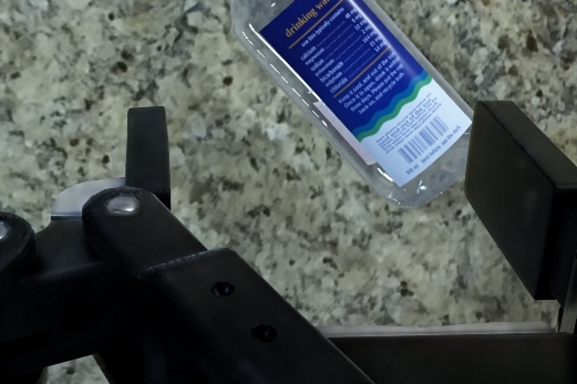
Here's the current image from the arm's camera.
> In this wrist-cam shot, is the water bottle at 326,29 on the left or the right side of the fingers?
right
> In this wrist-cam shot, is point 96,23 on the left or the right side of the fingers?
left
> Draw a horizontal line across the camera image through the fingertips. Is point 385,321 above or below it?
below
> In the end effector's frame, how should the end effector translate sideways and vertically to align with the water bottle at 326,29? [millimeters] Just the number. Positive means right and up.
50, -48
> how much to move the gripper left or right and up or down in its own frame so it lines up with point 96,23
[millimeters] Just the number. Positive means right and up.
-65, -64
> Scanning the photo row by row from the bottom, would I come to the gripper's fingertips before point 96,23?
yes
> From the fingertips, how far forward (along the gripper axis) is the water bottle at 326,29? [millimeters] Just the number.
229
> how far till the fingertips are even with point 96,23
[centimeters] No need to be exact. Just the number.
29
